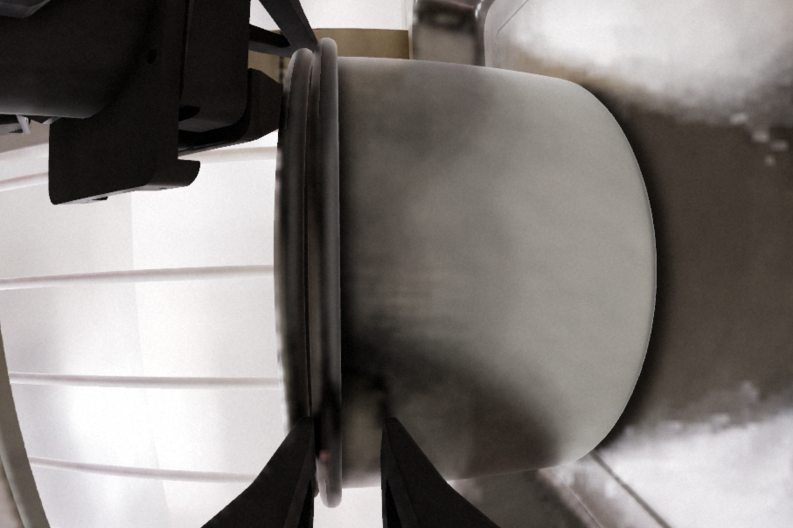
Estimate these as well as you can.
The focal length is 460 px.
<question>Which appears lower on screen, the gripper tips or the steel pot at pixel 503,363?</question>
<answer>The gripper tips.</answer>
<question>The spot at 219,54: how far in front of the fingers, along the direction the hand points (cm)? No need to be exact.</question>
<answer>4</answer>
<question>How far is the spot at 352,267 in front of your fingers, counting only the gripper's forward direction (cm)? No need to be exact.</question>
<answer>1</answer>
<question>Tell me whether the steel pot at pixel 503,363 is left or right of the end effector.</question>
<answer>right</answer>
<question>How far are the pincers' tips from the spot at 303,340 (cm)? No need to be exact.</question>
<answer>3</answer>
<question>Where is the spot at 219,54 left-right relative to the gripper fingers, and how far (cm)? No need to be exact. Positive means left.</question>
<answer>3</answer>
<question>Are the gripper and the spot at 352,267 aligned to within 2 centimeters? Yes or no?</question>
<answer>No.</answer>
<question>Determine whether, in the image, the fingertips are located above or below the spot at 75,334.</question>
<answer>Below.</answer>
